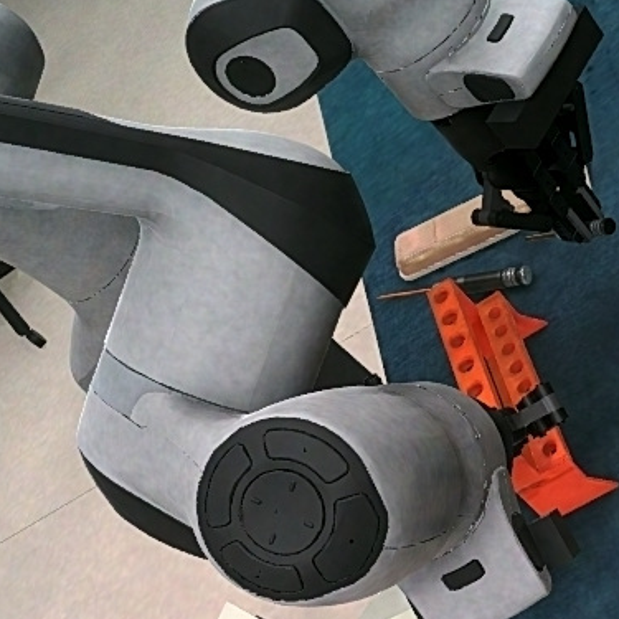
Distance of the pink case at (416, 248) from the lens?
Close to 93.4 cm.
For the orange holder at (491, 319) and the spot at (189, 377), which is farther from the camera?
The orange holder at (491, 319), by depth.
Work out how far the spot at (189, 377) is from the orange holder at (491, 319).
I get 41.5 cm.
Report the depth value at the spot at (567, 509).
70.6 cm from the camera.
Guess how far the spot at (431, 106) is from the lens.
Roughly 63.9 cm.
